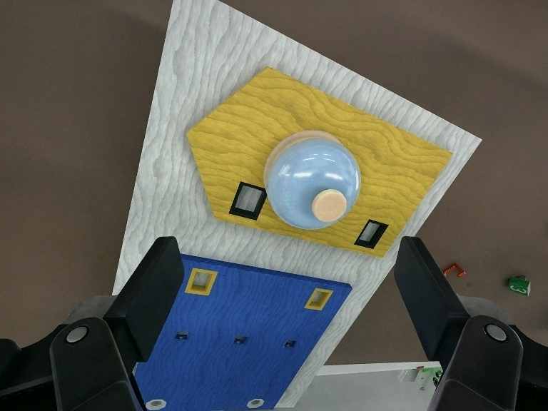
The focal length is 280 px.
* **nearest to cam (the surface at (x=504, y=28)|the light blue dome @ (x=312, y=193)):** light blue dome @ (x=312, y=193)
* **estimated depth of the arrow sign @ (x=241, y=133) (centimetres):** 17.2
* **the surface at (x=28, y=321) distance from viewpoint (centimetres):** 33.2
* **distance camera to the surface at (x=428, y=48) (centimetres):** 25.2
